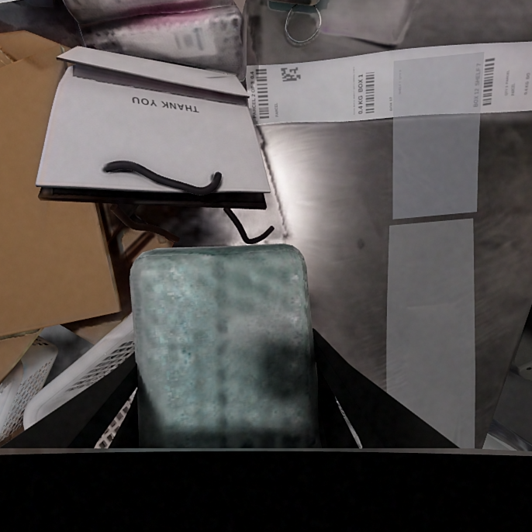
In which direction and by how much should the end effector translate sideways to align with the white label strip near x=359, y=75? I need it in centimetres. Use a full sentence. To be in line with the white label strip near x=359, y=75, the fingertips should slide 14.7 cm right.
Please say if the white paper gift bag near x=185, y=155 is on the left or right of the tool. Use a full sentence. Compared with the jaws, the white paper gift bag is off to the left.
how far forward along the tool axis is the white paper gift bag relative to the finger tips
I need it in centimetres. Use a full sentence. To be level with the white paper gift bag, the gripper must still advance 13.8 cm.
